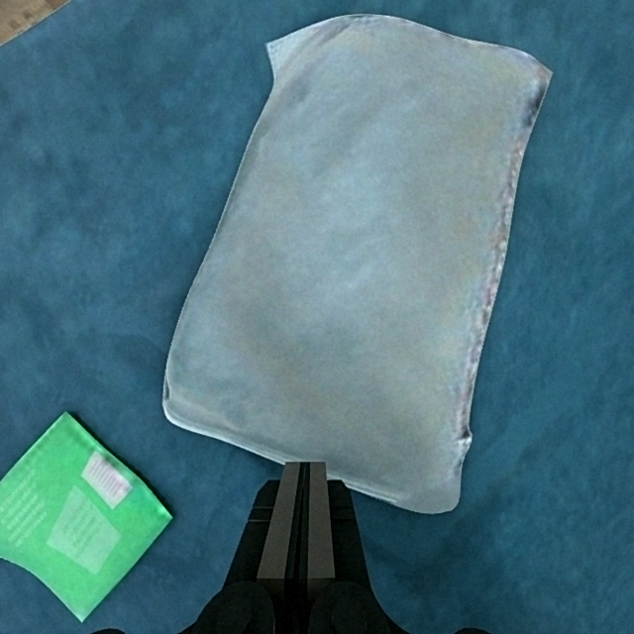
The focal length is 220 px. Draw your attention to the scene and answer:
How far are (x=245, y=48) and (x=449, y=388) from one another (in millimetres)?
263

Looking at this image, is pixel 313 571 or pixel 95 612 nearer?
pixel 313 571

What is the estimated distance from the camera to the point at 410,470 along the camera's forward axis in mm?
134

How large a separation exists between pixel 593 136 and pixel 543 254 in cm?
9.1

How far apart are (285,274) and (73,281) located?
0.15 meters

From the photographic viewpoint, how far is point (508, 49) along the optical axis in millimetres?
139

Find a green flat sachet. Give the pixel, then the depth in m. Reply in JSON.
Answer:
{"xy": [73, 539], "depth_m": 0.142}

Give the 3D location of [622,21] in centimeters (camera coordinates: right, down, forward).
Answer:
(21.7, -21.0, 15.9)

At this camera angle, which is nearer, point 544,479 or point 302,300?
point 302,300

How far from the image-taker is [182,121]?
155 millimetres

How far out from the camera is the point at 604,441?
0.15m

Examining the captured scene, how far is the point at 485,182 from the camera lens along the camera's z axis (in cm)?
12.9

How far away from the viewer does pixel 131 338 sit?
0.496 ft

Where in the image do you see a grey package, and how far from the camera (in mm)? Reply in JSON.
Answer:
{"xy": [342, 303], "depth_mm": 127}

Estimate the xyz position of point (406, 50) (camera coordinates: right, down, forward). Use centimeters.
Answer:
(5.3, -15.8, 13.2)

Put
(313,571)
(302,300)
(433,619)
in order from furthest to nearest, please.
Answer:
(433,619)
(302,300)
(313,571)

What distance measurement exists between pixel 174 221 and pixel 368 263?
134 mm

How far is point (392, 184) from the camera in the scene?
12.8 centimetres

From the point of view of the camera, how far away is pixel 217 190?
6.07 inches
